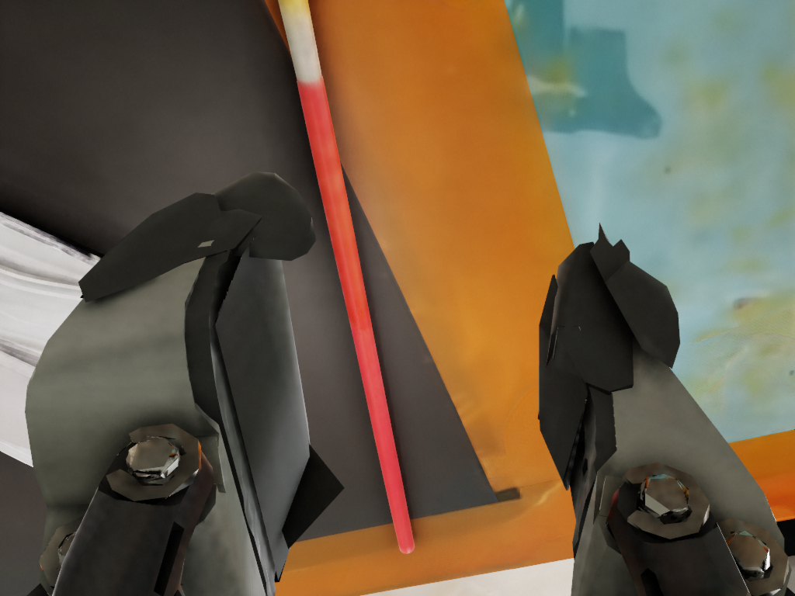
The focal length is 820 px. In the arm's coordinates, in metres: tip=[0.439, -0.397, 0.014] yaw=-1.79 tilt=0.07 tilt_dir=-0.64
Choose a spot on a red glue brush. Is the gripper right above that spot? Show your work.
Red glue brush: pixel (352, 290)
Spot straight below the gripper: (414, 63)
Error right in the picture ~ -0.019 m
Error up in the picture ~ -0.065 m
Picture right, in the arm's axes = (cos(yaw), sin(yaw)) = (cos(-1.79), sin(-1.79)) = (-0.217, -0.976)
Picture up, in the arm's axes = (-sin(yaw), cos(yaw)) = (0.976, -0.217)
Move = error right * picture right + error up * picture up = -0.019 * (-0.217, -0.976) + (-0.065) * (0.976, -0.217) = (-0.059, 0.033) m
Goal = tip + move = (0.439, -0.397) + (-0.059, 0.033) = (0.380, -0.364) m
Length of the move = sqrt((-0.059)**2 + 0.033**2) = 0.068 m
Lined up (within 0.02 m)? 0.068 >= 0.02, so no
